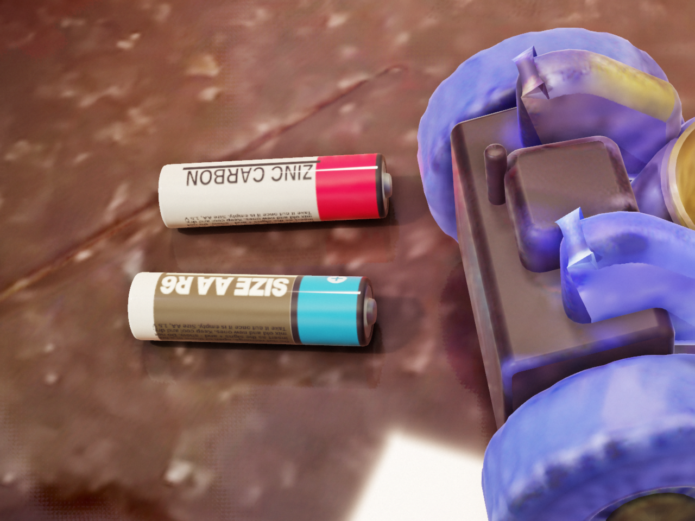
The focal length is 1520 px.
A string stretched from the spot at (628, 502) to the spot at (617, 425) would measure 1.9 cm.
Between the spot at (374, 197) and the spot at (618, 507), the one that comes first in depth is the spot at (618, 507).
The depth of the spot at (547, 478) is 23.3 cm.
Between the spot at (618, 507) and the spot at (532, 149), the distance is 6.2 cm.
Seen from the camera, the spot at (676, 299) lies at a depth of 24.1 cm.
